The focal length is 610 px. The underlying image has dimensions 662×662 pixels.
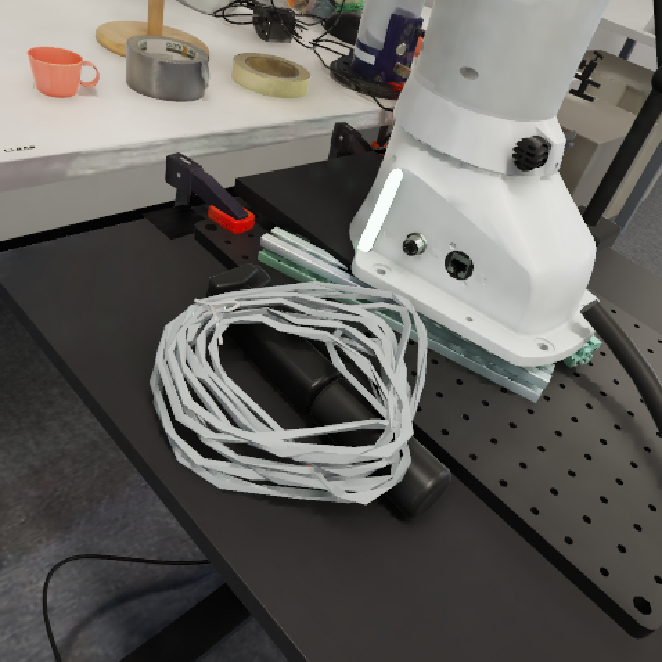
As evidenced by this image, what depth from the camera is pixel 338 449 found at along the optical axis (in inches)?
13.53

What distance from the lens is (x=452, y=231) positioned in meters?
0.445

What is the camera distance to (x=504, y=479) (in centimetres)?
39.9

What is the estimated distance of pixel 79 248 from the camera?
1.656 ft

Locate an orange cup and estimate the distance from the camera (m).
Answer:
(47, 68), 0.686 m

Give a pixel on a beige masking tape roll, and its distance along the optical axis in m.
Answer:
(291, 79), 0.887 m

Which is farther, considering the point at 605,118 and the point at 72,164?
the point at 605,118

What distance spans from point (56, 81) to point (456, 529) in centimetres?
64.9

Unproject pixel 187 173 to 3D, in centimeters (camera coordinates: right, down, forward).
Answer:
(-13.1, -14.4, 56.1)

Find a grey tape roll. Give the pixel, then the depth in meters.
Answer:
(151, 63), 0.757 meters

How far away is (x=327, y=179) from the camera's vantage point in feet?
1.995

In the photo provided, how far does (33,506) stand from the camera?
43.71 inches

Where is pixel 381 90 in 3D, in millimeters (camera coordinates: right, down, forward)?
(81, -386, 980)

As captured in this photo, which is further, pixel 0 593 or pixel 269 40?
pixel 269 40

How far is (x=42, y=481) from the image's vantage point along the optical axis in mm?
1152

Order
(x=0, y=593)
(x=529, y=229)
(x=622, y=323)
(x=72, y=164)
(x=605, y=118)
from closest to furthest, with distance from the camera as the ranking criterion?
1. (x=529, y=229)
2. (x=622, y=323)
3. (x=72, y=164)
4. (x=0, y=593)
5. (x=605, y=118)

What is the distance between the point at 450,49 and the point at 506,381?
0.240 meters

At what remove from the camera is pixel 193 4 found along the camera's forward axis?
3.732ft

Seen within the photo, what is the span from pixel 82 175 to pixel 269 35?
0.580 m

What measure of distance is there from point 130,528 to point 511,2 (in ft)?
3.440
